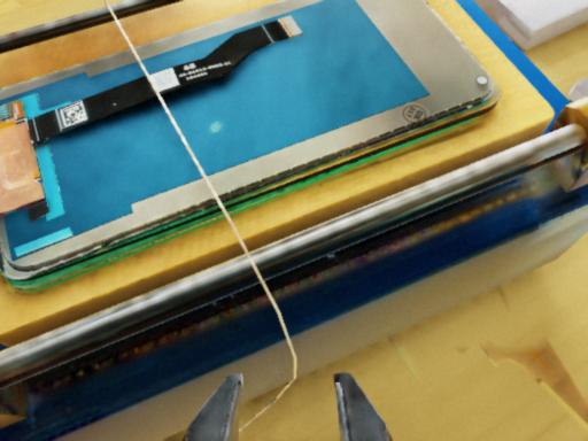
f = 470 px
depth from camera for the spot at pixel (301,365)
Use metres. 0.198 metres
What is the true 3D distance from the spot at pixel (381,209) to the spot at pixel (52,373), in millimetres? 113 millimetres
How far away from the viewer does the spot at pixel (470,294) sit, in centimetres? 22.2 centimetres
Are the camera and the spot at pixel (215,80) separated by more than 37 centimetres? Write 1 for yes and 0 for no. 0
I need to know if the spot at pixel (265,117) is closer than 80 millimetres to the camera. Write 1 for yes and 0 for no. 0
